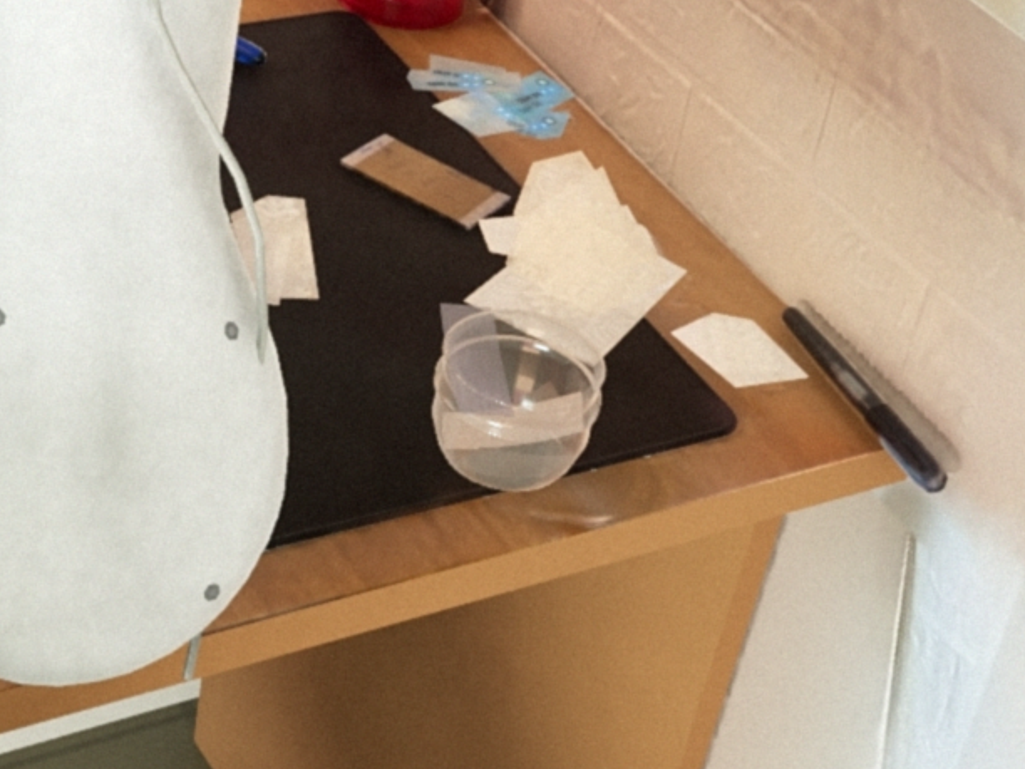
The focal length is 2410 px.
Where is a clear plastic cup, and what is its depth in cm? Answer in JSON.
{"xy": [508, 453], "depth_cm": 105.2}
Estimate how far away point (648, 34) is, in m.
1.280
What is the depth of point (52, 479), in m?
0.578
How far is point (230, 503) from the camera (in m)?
0.608
